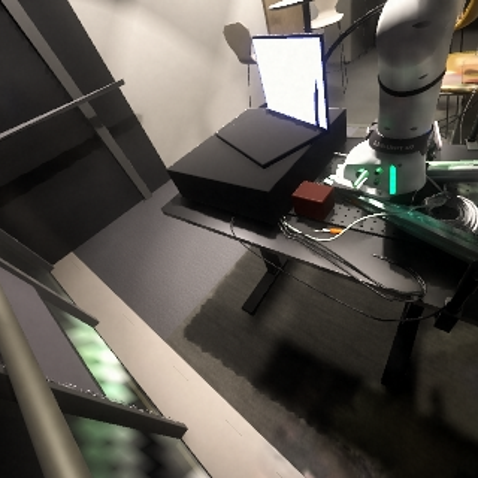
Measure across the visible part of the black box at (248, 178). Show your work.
Physical size: about 53.0 cm
Edge pixels: (181, 193), (331, 160)
Size in pixels = sqrt((331 - 181)^2 + (193 - 160)^2) = 154 px
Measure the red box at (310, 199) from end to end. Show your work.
Physical size: about 12.0 cm
Edge pixels: (291, 195), (334, 205)
Size in pixels = sqrt((334 - 291)^2 + (205 - 195)^2) = 44 px
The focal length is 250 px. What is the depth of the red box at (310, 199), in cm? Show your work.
Depth = focal length * physical size / size in pixels = 250 * 12.0 / 44 = 68.2 cm
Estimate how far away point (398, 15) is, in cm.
35.2
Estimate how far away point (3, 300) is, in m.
0.522
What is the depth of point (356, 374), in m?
1.083
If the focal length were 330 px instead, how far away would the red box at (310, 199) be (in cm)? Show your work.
Depth = focal length * physical size / size in pixels = 330 * 12.0 / 44 = 90.0 cm
